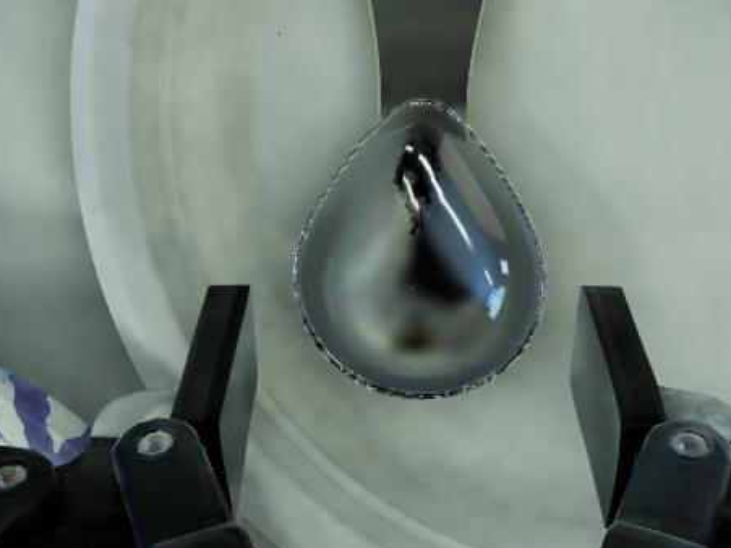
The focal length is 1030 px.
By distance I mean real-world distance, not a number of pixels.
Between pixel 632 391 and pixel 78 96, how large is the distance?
0.387 ft

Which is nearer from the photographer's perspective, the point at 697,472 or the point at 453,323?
the point at 697,472

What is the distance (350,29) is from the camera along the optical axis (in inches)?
8.49

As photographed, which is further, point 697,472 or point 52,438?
point 52,438

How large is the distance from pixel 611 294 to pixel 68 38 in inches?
4.97

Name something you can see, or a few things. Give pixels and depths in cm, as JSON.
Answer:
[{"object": "metal scoop", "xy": [368, 255], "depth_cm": 21.1}]

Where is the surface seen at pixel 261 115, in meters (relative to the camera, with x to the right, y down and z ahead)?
(-0.022, -0.033, 0.217)

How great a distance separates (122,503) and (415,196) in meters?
0.100

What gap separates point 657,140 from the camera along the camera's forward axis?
0.705ft

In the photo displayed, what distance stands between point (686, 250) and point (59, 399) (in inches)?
5.43

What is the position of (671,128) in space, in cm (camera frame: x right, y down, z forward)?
(6.4, -3.0, 21.5)

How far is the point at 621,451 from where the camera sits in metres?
0.149

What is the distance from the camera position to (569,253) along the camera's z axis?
0.217 metres

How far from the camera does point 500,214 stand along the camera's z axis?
205 mm

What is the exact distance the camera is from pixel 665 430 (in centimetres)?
14.0

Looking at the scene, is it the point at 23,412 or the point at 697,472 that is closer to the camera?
the point at 697,472

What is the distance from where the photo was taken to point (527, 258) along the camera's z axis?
20.0 cm

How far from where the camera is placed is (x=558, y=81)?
215 millimetres
